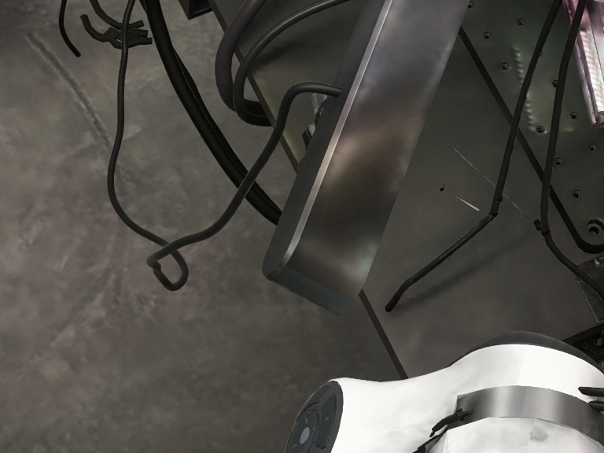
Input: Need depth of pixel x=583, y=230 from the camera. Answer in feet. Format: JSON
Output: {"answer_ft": 5.1}
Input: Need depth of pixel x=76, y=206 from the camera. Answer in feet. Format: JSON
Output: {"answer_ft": 8.3}
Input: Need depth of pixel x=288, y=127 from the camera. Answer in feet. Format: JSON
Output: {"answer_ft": 5.1}
